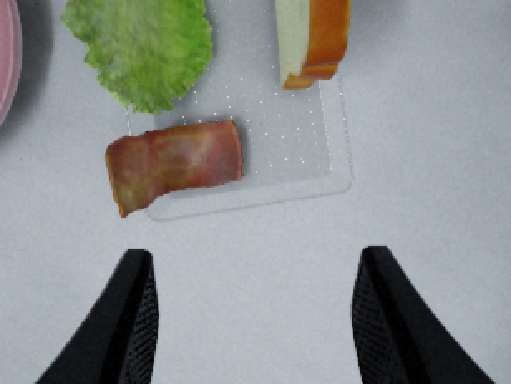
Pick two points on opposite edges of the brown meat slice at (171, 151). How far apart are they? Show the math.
Real span ≈ 4.4 cm
Endpoints: (164, 129), (183, 189)
Span in pixels = √((183 − 164)² + (189 − 129)²) = 63 px
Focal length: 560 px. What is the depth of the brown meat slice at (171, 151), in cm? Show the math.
Depth = focal length × real span ÷ span in pixels = 560 × 4.4 ÷ 63 = 39.1 cm
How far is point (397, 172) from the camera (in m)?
0.397
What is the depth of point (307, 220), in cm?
40.6
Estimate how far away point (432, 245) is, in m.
0.404
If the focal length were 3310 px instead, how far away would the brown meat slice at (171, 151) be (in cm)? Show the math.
Depth = focal length × real span ÷ span in pixels = 3310 × 4.4 ÷ 63 = 231.2 cm
